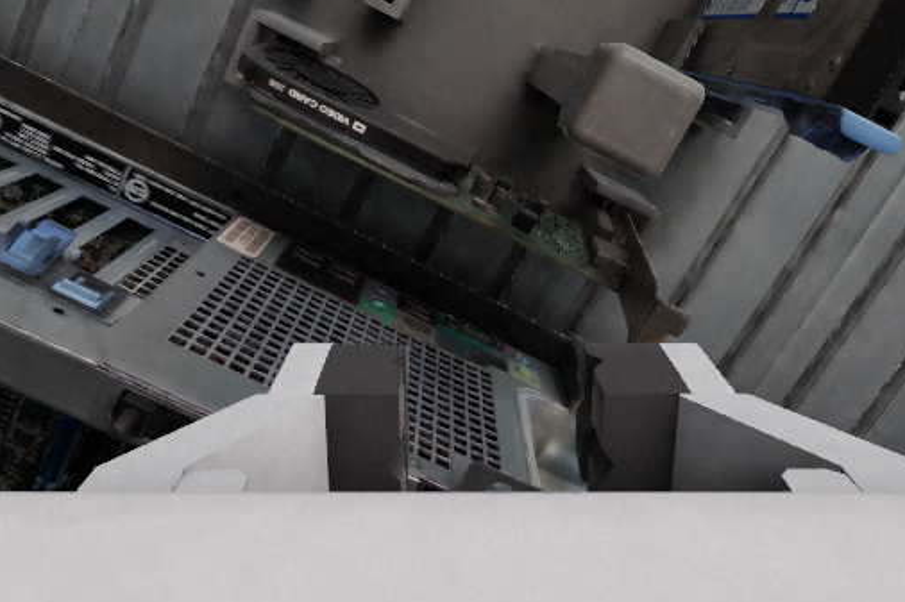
In this image, the depth of pixel (106, 40) is roughly 342 mm.
I need to move sideways to line up with pixel (106, 40), and the move is 158 mm to the left.
In the gripper frame, the vertical correction needed to align with pixel (106, 40) is 41 mm up.
